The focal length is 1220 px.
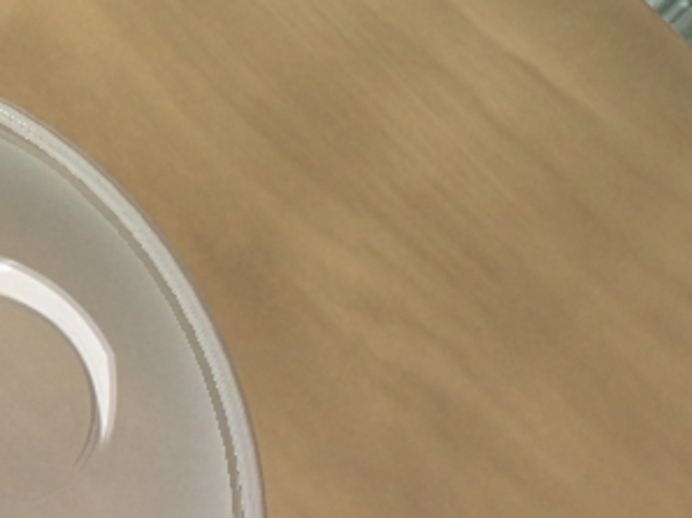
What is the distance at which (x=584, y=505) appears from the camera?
0.28 m

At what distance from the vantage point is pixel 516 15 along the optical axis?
271mm

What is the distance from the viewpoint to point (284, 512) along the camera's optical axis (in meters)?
0.29

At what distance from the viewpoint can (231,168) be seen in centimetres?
28.4

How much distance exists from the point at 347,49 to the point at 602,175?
0.206ft

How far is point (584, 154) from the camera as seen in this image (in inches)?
10.75

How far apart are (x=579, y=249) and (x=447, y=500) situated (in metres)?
0.07

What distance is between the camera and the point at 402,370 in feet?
0.94

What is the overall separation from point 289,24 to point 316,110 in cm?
2.1

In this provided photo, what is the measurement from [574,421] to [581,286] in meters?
0.03

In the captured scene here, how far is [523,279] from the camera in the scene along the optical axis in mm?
279

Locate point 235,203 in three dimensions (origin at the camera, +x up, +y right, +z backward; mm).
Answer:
(13, -26, -285)

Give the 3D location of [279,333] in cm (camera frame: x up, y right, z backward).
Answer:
(-1.7, -1.6, -28.8)

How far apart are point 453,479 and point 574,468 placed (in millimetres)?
27

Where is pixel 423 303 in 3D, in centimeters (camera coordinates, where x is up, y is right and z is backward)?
(-1.0, 1.7, -28.2)

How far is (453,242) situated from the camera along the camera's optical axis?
280 mm

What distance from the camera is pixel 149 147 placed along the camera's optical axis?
0.29 metres
